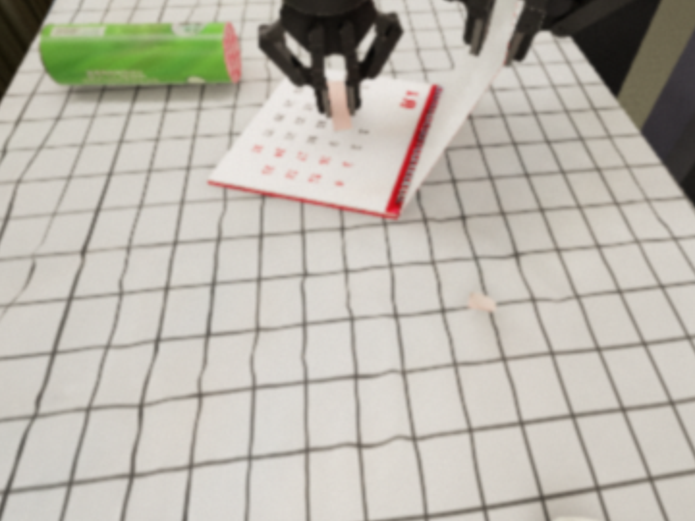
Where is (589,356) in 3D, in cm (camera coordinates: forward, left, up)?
(36.4, -18.7, -7.3)

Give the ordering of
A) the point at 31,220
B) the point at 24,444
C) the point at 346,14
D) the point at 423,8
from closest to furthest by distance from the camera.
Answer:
1. the point at 24,444
2. the point at 346,14
3. the point at 31,220
4. the point at 423,8

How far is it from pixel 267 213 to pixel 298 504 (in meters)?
0.246

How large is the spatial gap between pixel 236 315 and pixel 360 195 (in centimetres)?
15.5

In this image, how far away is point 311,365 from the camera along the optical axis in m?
0.379

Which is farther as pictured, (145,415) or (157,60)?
(157,60)

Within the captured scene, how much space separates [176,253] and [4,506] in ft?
0.657

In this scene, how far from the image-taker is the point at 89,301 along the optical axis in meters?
0.424

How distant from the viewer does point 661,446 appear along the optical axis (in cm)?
32.5

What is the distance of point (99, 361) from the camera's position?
0.394 m

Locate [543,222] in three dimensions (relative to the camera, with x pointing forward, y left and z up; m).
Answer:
(0.438, -0.184, 0.035)

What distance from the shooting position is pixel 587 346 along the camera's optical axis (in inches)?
14.51

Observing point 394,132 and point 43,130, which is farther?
point 43,130

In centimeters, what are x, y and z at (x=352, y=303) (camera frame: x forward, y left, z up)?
(40.5, -0.6, -3.4)

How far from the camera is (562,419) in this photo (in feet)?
1.119

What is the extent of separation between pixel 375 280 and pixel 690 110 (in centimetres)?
57.6

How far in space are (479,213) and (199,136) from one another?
306mm

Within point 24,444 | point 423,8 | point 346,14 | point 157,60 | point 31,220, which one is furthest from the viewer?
point 423,8

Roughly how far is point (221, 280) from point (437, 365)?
0.192m

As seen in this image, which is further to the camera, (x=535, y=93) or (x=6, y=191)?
(x=535, y=93)

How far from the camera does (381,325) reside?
1.287 feet

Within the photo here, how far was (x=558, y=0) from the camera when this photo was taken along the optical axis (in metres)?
0.267

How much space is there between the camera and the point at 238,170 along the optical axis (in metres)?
0.489
